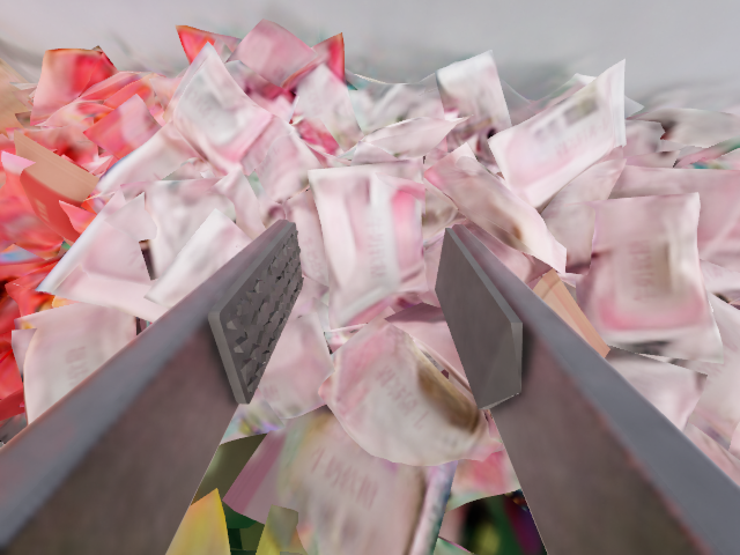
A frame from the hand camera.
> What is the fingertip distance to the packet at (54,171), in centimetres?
About 15.3 cm straight-line.
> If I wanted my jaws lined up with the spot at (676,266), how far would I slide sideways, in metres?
Roughly 0.118 m right for the spot at (676,266).
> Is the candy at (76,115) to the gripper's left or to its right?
Left, that's it.
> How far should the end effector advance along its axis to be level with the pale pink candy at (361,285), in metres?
Still 0.006 m.
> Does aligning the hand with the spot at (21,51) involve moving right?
No.
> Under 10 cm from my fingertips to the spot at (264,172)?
Yes.
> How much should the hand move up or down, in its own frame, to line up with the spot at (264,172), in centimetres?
Shift 2.2 cm up.
